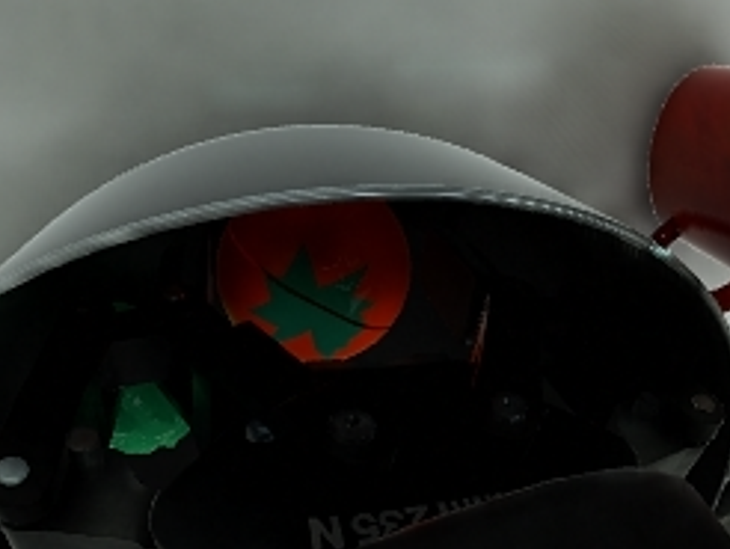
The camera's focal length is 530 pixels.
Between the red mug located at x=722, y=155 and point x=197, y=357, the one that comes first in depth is point x=197, y=357.
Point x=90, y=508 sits 68 mm from the camera.
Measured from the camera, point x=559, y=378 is 135 mm away.
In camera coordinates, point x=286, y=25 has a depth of 155 mm.
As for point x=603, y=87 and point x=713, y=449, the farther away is point x=603, y=87.
